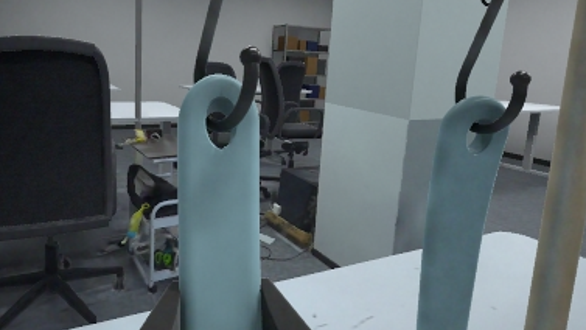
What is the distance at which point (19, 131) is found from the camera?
3.855 ft

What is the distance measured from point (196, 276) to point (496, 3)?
0.132 m

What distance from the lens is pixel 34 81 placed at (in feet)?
3.669

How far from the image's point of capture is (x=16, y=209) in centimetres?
122.6

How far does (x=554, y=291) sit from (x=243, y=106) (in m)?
0.196

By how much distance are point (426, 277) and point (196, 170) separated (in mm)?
114

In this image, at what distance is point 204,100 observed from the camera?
97 millimetres

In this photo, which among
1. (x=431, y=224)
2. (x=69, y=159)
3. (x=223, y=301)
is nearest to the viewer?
(x=223, y=301)

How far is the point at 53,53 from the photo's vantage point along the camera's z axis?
3.608 feet

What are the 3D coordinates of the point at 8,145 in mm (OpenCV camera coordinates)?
(-1001, -61, 1176)

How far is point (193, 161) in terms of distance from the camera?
0.096 m

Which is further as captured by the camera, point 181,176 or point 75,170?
point 75,170

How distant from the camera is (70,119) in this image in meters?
1.253

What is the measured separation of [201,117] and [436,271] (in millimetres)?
118

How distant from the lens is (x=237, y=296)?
0.311 feet

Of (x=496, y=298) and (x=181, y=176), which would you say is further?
(x=496, y=298)

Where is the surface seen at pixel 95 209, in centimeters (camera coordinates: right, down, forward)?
(-76.8, 17.4, 138.5)
